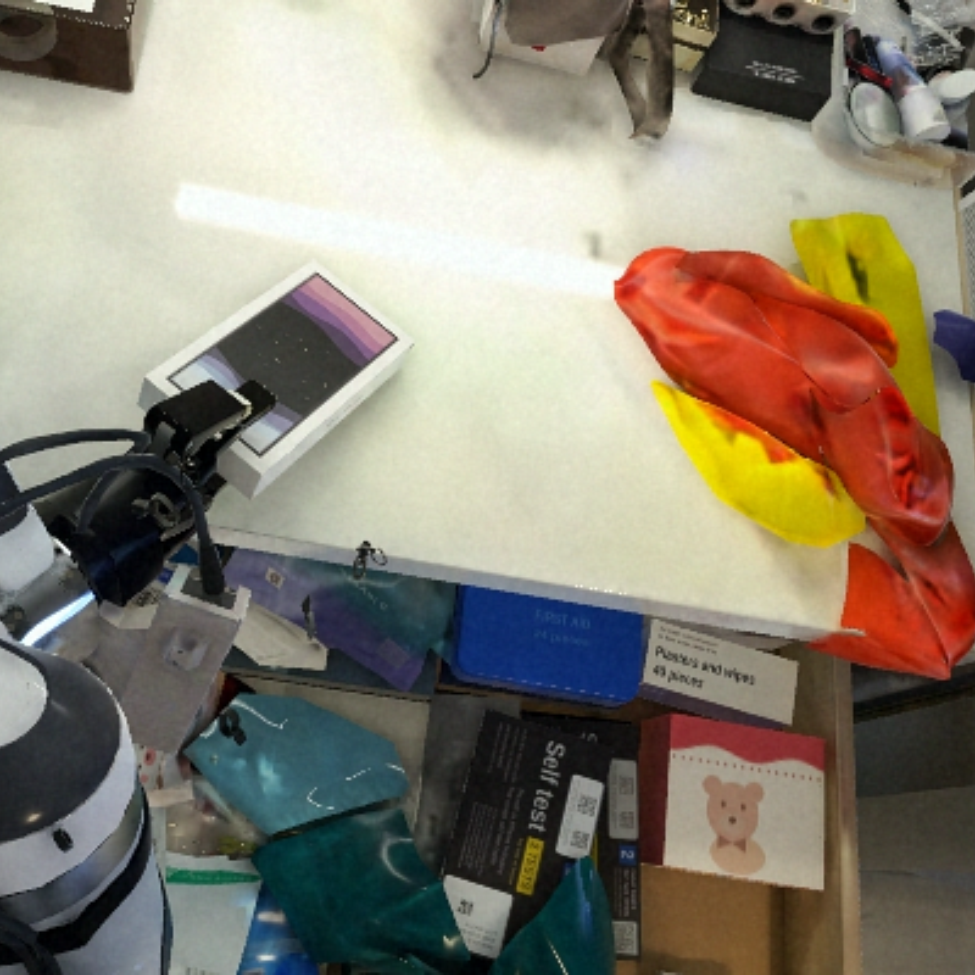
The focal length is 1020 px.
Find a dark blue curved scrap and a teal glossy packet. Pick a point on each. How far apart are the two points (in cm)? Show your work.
Dark blue curved scrap: pixel (961, 337), depth ≈ 78.9 cm
Teal glossy packet: pixel (274, 766), depth ≈ 76.8 cm
Gap across the image ≈ 62.3 cm
Depth gap = 78.9 − 76.8 = 2.1 cm
Distance = √(gap across the image² + depth gap²) = √(62.3² + 2.1²) = 62.3 cm
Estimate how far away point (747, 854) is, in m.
0.79
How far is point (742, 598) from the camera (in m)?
0.72
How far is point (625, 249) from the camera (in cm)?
81.0
